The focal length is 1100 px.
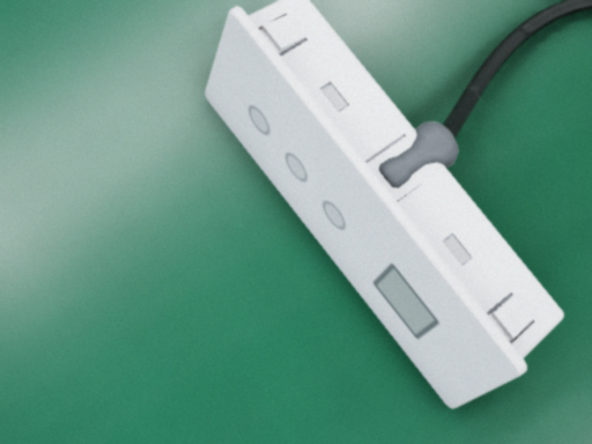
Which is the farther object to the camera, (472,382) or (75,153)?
(75,153)

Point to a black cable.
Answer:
(457,124)

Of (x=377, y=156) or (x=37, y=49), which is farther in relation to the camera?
(x=37, y=49)

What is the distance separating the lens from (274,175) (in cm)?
37.6

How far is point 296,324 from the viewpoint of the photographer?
375 millimetres

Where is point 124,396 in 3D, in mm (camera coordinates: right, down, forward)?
(-58, 59, 370)

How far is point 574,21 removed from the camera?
0.396 meters

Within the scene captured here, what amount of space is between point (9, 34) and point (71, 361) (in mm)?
119

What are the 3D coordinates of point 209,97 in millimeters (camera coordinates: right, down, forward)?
(-30, -43, 384)

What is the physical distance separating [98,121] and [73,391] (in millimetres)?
94

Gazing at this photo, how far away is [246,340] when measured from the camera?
0.374 metres

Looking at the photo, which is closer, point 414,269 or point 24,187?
point 414,269

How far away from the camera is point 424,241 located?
0.319 meters

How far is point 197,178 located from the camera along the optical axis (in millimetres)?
384

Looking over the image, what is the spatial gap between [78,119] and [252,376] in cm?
10.9

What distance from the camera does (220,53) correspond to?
0.356 meters

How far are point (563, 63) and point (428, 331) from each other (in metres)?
0.116

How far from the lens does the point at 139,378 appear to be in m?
0.371
